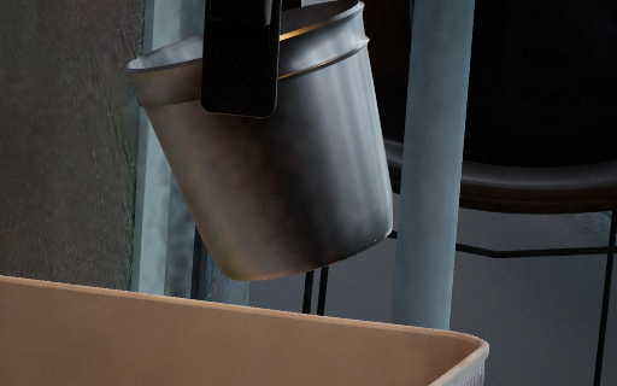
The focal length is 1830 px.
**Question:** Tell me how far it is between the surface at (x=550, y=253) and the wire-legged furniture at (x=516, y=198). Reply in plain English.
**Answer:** In the real scene, the surface at (x=550, y=253) and the wire-legged furniture at (x=516, y=198) are separated by 0.08 m, point to point.

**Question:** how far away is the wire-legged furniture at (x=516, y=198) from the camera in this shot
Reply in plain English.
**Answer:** The camera is separated from the wire-legged furniture at (x=516, y=198) by 2.13 m.

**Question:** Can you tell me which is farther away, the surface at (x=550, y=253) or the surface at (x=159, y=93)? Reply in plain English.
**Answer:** In terms of distance to the camera, between the surface at (x=550, y=253) and the surface at (x=159, y=93) the larger belongs to the surface at (x=550, y=253).

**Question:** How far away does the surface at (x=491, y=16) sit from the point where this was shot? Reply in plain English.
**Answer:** The surface at (x=491, y=16) sits 2.25 m from the camera.

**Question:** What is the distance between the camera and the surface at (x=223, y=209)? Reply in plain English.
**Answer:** Relative to the camera, the surface at (x=223, y=209) sits at a depth of 0.55 m.

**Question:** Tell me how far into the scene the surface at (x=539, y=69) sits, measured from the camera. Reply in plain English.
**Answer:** In this image, the depth of the surface at (x=539, y=69) is roughly 2.26 m.

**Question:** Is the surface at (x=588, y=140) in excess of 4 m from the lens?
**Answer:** no

